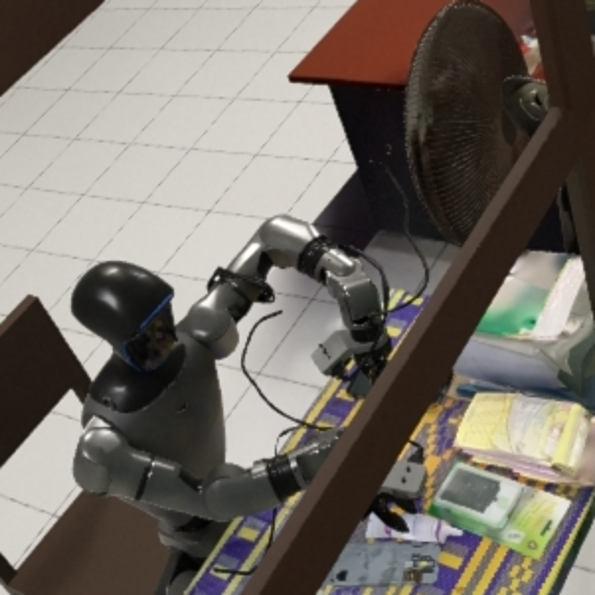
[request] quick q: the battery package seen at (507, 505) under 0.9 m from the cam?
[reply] no
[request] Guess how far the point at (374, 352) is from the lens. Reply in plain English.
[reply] The point at (374, 352) is at a depth of 1.69 m.
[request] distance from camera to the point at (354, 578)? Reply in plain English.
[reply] The point at (354, 578) appears at a camera distance of 1.65 m.
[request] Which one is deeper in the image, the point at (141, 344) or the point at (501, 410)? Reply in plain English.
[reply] Between the point at (141, 344) and the point at (501, 410), the one that lies farther from the camera is the point at (501, 410).
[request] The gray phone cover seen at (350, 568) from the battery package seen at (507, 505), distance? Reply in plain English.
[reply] The distance from the gray phone cover seen at (350, 568) to the battery package seen at (507, 505) is 0.25 m.
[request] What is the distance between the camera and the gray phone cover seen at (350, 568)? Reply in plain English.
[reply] The estimated depth of the gray phone cover seen at (350, 568) from the camera is 1.66 m.
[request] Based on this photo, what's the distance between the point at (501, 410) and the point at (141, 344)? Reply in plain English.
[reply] Between the point at (501, 410) and the point at (141, 344), the distance is 0.58 m.
